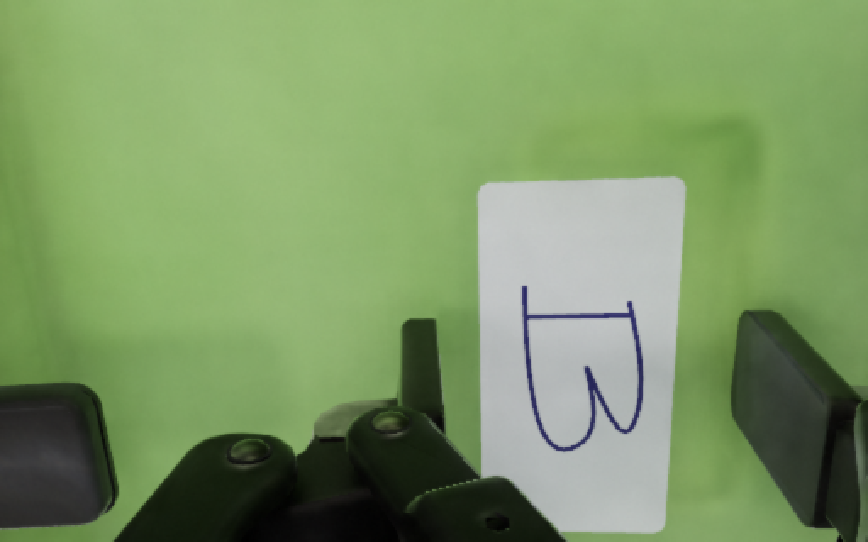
the surface at (356, 214) depth estimate (mm) = 168
the surface at (56, 104) up/down from approach axis (gripper frame) (mm; count down as positive) = -44
gripper approach offset of the surface at (650, 138) (mm) = 6
the surface at (650, 138) lateral position vs fingertips (mm; positive means right) = 11
